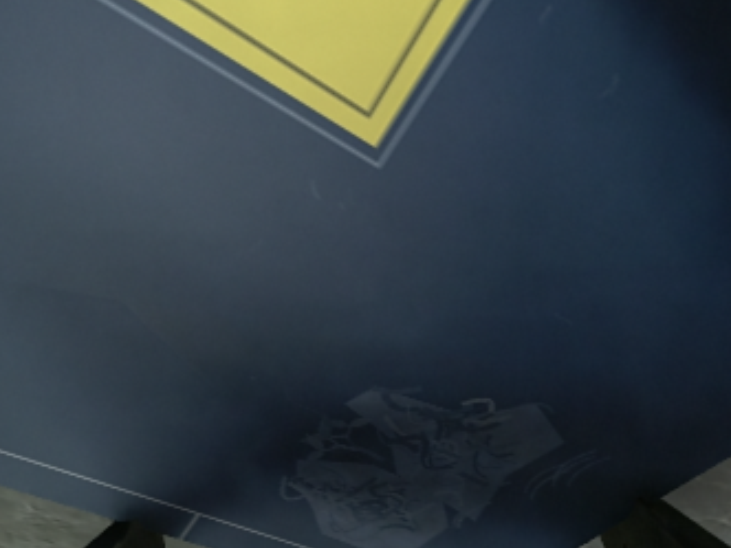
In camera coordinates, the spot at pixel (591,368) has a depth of 0.064m.
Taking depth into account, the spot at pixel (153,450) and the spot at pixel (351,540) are 0.041m apart.
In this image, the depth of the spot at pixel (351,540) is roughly 0.089m.
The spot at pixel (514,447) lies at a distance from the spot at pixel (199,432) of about 0.050m.
